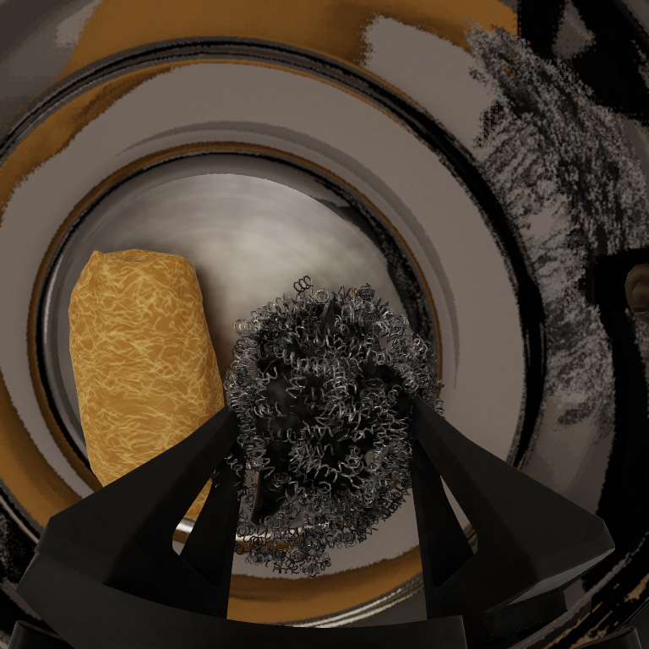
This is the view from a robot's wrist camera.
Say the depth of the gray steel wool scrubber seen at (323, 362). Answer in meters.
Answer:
Maybe 0.10 m.
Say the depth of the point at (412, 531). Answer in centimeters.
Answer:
I'd say 14 cm.
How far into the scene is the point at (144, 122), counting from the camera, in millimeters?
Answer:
Somewhere near 102 mm.
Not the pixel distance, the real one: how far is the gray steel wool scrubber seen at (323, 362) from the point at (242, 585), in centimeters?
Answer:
It's about 17 cm.
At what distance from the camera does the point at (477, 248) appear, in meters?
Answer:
It's about 0.10 m away.
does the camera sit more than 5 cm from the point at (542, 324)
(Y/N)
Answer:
Y
